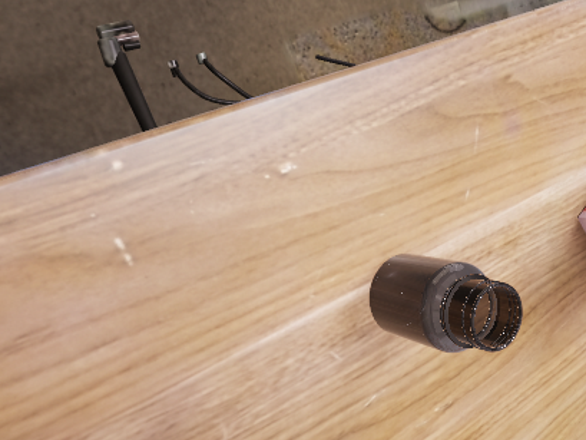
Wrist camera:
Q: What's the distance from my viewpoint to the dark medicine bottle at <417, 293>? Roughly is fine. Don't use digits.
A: Thirty centimetres
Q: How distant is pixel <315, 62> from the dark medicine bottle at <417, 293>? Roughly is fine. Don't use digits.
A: One hundred six centimetres
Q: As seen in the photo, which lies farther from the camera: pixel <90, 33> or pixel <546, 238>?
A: Pixel <90, 33>
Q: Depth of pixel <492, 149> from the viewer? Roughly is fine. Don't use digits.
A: Thirty-eight centimetres
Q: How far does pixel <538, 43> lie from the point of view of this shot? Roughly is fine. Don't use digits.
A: Thirty-nine centimetres
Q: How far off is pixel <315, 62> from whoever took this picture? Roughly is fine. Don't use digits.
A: One hundred thirty centimetres
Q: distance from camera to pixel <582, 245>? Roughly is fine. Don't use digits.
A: Forty-two centimetres
